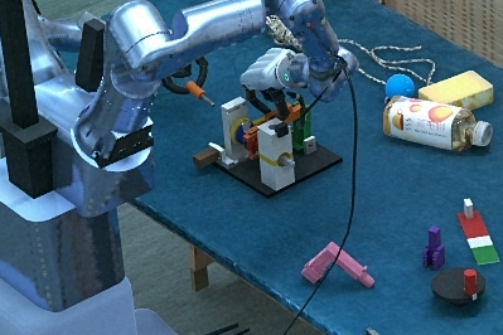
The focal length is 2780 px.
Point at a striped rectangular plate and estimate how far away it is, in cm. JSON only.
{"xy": [480, 241], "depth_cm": 438.7}
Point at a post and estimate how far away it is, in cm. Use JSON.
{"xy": [232, 111], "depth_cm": 456.1}
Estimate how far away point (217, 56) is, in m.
4.931
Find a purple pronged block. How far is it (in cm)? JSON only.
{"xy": [438, 257], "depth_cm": 432.2}
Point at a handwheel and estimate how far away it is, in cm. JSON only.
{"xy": [450, 283], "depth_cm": 424.1}
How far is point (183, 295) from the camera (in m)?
5.552
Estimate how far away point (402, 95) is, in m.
4.728
